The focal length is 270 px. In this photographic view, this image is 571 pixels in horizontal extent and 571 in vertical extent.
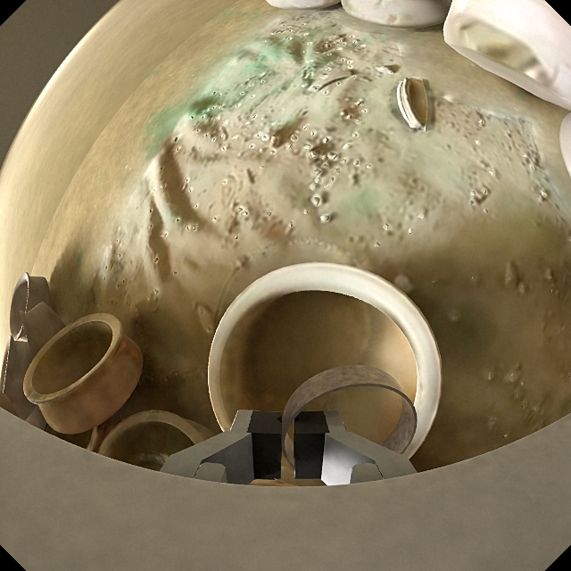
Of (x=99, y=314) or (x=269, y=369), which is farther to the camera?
(x=99, y=314)

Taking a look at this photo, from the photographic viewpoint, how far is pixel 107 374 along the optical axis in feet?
0.598

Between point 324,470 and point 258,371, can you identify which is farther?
point 258,371

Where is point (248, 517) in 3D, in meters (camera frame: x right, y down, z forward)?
(-0.005, 0.032, 0.026)

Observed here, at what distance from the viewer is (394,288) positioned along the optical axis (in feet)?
0.378

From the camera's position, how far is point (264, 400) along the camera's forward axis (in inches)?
7.17

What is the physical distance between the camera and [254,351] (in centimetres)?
18.9

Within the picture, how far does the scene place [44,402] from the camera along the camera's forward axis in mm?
136

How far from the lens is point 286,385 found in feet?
0.613

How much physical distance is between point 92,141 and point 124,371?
0.500m

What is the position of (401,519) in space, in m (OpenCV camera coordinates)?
(0.016, 0.032, 0.024)

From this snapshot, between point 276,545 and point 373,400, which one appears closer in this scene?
point 276,545

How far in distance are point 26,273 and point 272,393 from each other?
0.490m

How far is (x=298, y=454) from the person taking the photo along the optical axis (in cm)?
6.6

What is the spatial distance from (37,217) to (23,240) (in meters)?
0.147

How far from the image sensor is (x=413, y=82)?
181 mm

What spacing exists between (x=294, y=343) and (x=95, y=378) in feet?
0.548
